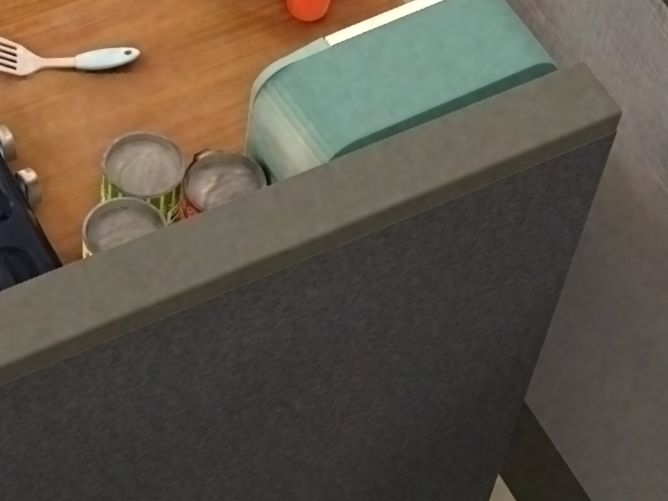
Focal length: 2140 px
Measure how far point <265, 120> and the white slotted spatula at pixel <106, 58> are from each other. In feet, please. Answer in a sentence.

Point <265, 120> and the white slotted spatula at pixel <106, 58> sit about 0.7 feet from each other.

What's the distance to the white slotted spatula at pixel <106, 58> from the camera position in feet? Answer in a sentence.

The estimated depth of the white slotted spatula at pixel <106, 58> from the camera is 5.7 feet.

What's the depth of point <146, 123> in this frame in feet? Tell me briefly.

Along the camera's viewing axis, point <146, 123> is 5.6 feet out.

I'd like to know the distance between point <146, 123> and point <323, 141>. In feet, please. Answer in a sentence.

Measured in 3D, the distance from point <146, 123> to point <323, 141> is 0.7 feet.

